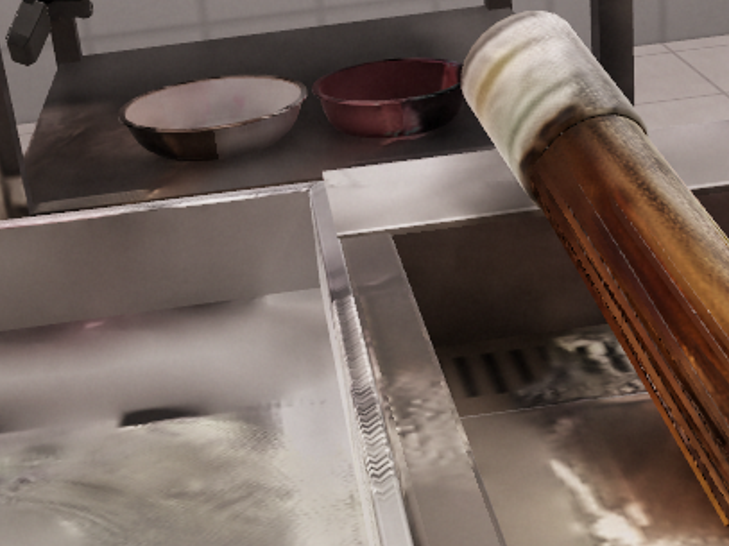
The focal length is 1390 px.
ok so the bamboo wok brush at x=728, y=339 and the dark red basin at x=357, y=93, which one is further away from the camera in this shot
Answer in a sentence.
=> My answer is the dark red basin.
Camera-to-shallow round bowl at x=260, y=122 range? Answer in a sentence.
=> It's roughly 1.644 metres from the lens.
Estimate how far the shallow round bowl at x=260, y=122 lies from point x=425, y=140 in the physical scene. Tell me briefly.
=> About 0.196 metres apart.
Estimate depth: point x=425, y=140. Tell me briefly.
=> Looks like 1.662 metres.
